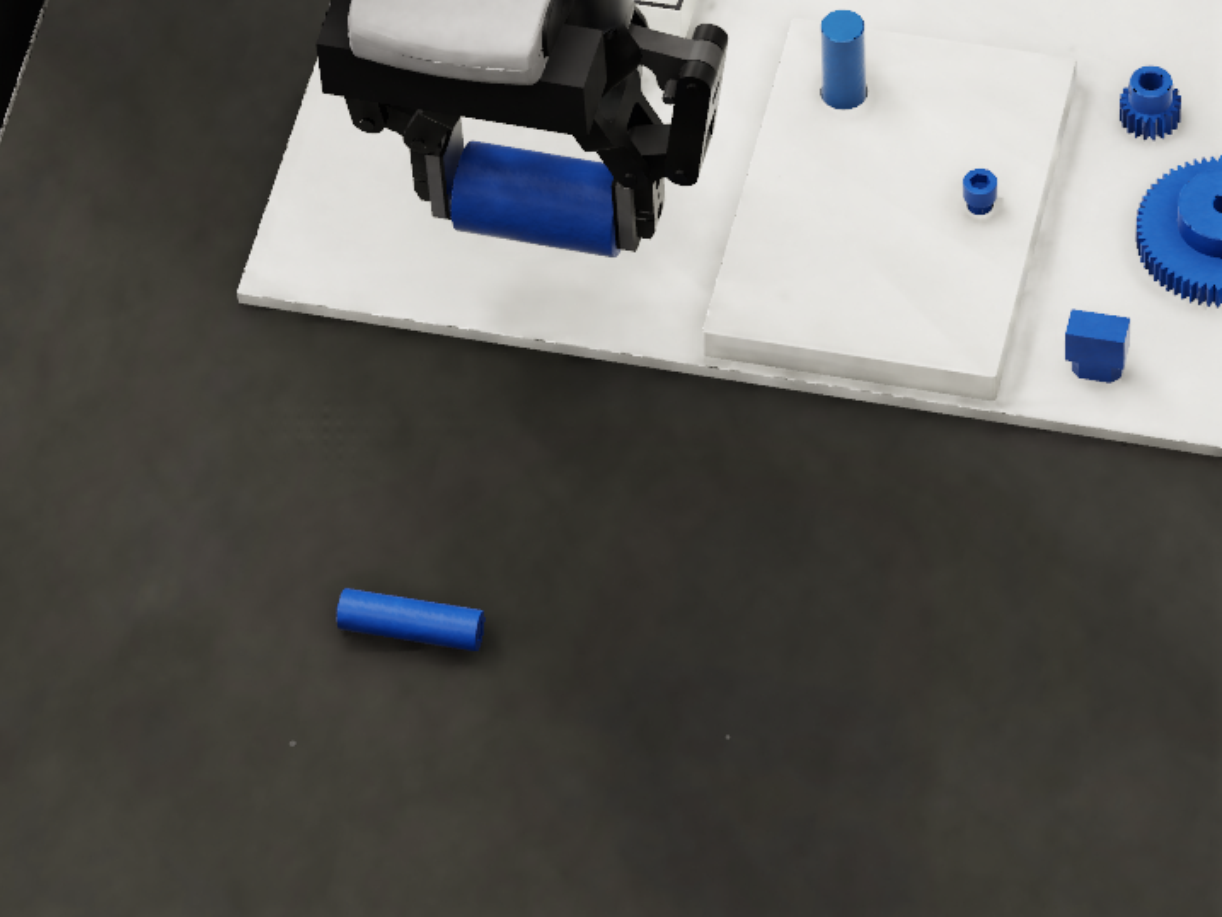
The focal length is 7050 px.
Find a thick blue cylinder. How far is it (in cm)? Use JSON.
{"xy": [513, 178], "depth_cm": 243.9}
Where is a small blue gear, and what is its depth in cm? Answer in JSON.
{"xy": [1144, 113], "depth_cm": 250.2}
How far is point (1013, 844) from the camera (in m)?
2.33
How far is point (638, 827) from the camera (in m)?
2.34
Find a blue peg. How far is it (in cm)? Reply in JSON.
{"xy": [839, 75], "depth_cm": 249.6}
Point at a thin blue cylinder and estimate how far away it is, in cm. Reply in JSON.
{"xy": [455, 619], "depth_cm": 238.4}
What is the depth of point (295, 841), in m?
2.35
